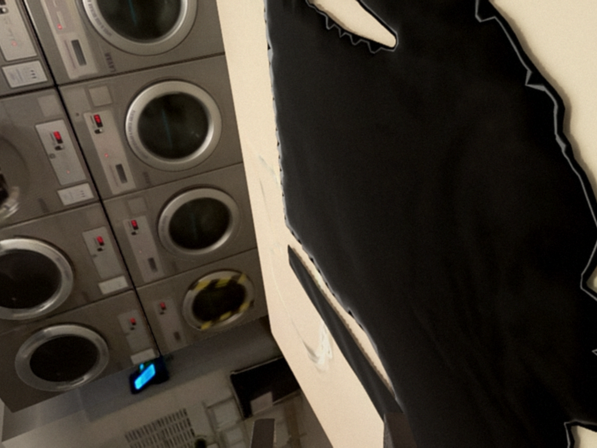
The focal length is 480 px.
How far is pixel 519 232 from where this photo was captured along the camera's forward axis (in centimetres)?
29.1

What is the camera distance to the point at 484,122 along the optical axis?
290 mm

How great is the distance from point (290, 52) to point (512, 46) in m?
0.33

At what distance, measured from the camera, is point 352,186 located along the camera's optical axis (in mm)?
498

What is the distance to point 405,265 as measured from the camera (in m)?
0.44

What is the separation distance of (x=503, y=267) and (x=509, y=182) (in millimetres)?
62

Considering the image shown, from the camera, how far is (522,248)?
0.960ft

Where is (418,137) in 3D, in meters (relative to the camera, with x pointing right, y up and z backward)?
(0.090, 0.065, -0.360)

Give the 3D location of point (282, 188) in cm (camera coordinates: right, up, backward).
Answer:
(-2.4, 5.4, -74.2)

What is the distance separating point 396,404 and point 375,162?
0.31 m

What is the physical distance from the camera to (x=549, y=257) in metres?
0.27

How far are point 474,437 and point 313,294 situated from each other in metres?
0.37

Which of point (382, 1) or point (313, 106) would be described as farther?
point (313, 106)

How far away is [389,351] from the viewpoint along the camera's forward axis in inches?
21.64

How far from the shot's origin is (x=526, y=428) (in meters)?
0.35

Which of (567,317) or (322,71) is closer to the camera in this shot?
(567,317)

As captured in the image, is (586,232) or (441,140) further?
(441,140)
